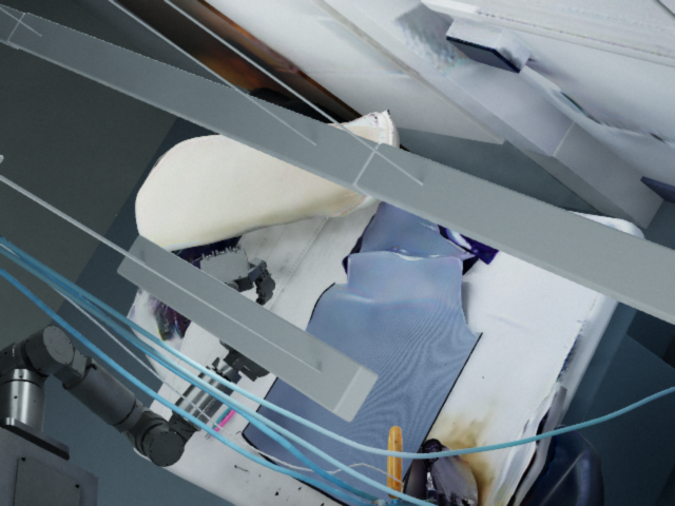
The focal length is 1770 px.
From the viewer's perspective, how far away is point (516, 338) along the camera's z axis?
311.9 cm

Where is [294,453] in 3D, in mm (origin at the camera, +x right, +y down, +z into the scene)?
(-64, 303, 2675)

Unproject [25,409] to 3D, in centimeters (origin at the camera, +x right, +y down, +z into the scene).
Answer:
(-56.9, 28.6, 323.6)

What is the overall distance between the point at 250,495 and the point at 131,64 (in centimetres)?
112.1

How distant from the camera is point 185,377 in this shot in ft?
8.374

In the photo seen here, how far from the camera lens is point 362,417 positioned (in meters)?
3.325

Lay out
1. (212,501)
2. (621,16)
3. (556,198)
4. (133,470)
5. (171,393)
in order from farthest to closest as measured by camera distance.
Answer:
(133,470)
(212,501)
(556,198)
(171,393)
(621,16)

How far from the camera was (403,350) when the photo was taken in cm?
333.2

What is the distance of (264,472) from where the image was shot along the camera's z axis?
347.1 cm

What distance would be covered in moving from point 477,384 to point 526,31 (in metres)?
0.696

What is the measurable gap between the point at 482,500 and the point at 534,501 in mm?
116

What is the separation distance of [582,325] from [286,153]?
0.975 metres

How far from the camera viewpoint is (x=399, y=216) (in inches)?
135.34

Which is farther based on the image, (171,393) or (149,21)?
(149,21)

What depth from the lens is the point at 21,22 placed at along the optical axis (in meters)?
2.941

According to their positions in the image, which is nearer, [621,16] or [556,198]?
[621,16]

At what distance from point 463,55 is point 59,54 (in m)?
1.163

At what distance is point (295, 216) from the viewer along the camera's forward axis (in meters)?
3.608

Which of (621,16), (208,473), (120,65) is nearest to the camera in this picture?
(120,65)

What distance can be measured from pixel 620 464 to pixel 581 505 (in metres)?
0.795

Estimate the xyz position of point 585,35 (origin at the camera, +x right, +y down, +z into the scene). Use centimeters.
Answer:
(44.4, -38.9, 316.9)

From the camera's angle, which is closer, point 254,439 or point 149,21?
point 254,439

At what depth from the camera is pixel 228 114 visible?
92.88 inches
